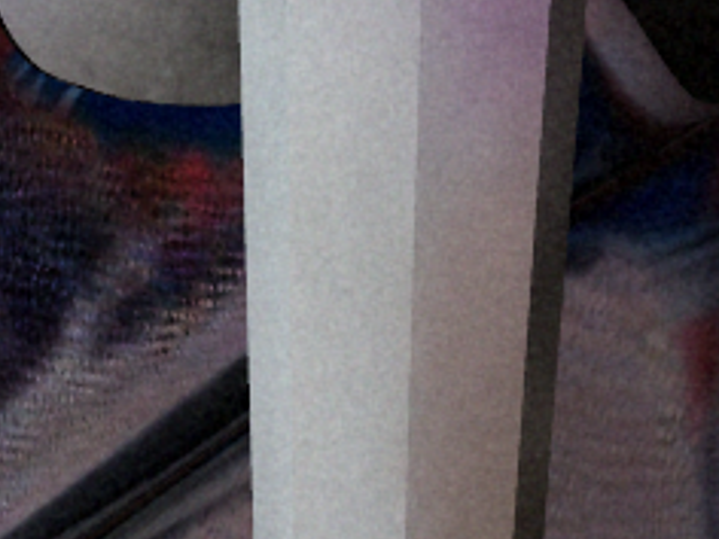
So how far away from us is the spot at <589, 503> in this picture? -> Approx. 22.8 cm.
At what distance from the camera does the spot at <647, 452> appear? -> Approx. 22.6 cm.
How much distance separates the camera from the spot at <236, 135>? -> Approx. 24.2 cm.
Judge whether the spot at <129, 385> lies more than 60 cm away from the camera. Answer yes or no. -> No.
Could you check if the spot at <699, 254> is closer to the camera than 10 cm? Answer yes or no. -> No.
